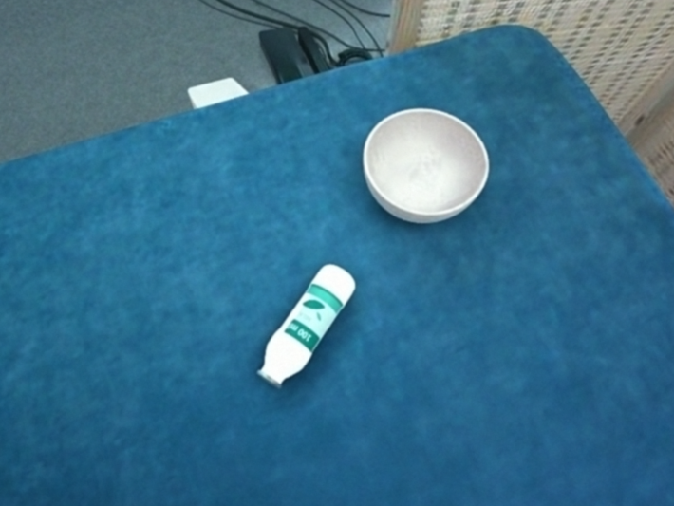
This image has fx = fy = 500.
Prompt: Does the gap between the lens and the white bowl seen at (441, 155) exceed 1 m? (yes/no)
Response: no

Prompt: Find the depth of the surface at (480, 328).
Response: ~0.472 m

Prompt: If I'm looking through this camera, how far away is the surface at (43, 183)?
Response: ~0.520 m

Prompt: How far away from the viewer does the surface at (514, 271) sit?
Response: ~0.495 m

